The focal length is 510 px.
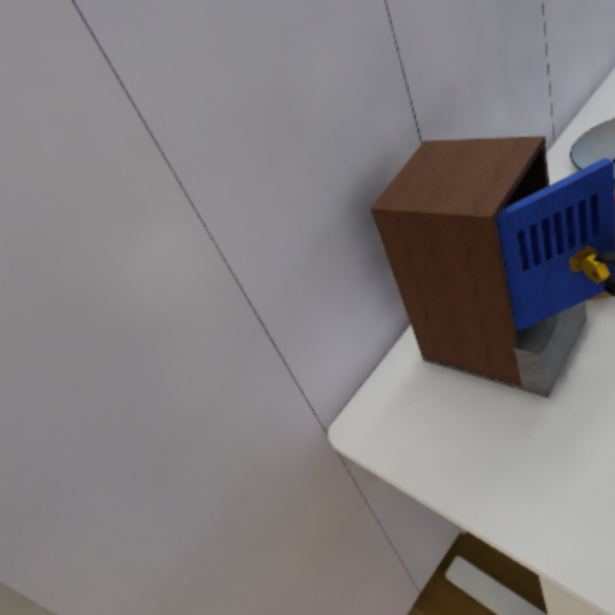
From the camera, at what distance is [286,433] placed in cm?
79.9

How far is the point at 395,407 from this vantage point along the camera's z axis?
0.860m

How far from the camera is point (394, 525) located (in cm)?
115.2

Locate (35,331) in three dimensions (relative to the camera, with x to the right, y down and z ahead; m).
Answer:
(-0.272, 0.024, 0.456)

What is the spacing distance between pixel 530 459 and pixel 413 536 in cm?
58.0

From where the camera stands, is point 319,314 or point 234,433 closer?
point 234,433

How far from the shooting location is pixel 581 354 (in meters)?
0.836

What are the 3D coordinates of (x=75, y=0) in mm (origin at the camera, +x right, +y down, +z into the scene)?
(-208, -273, 405)

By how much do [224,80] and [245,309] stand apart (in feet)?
0.917

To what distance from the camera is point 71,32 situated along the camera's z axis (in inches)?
16.12

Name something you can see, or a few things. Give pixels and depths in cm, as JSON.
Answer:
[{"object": "closet", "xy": [520, 267], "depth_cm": 67.7}]

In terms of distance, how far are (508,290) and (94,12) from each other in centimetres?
56.1

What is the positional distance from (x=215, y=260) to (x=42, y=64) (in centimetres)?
28.4

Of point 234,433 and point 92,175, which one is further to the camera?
point 234,433

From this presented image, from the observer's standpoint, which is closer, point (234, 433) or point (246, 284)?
point (246, 284)

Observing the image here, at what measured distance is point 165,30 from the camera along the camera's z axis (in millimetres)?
476

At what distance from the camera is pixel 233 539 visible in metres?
0.770

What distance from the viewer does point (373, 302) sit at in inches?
34.32
